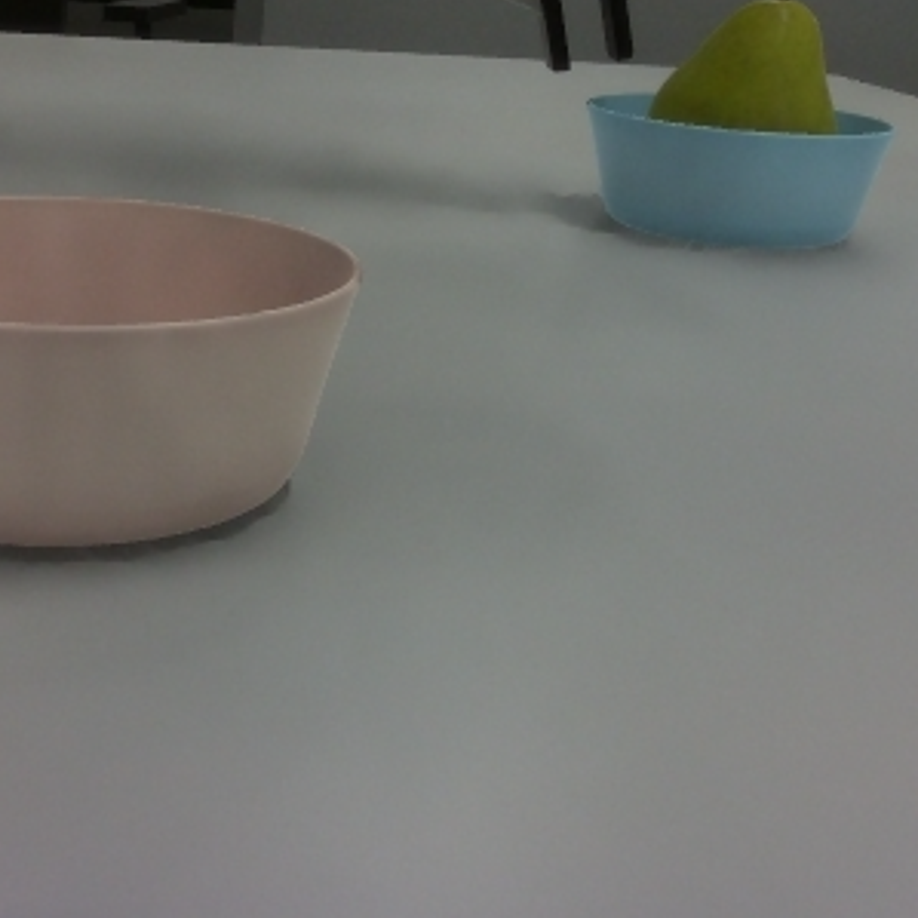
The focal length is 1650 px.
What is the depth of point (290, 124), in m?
0.88
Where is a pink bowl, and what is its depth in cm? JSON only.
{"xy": [145, 431], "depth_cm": 28.8}
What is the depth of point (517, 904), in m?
0.20
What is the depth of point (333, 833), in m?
0.21
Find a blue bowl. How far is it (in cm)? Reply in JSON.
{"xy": [778, 185], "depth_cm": 60.3}
